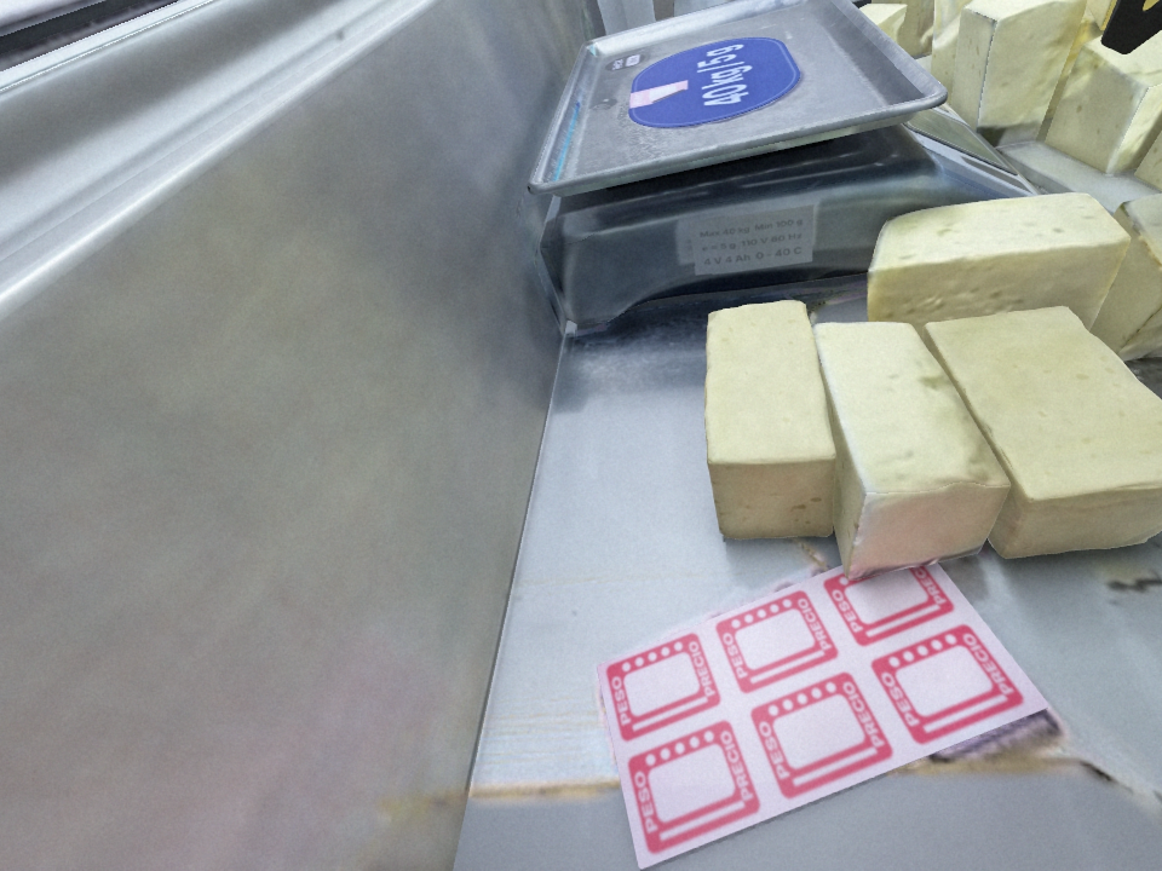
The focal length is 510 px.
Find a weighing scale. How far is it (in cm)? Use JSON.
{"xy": [712, 68], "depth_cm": 42.4}
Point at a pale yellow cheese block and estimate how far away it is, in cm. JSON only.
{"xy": [1062, 439], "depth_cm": 20.3}
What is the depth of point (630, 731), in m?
0.22
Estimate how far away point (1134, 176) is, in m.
0.37
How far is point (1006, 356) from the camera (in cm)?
23.5
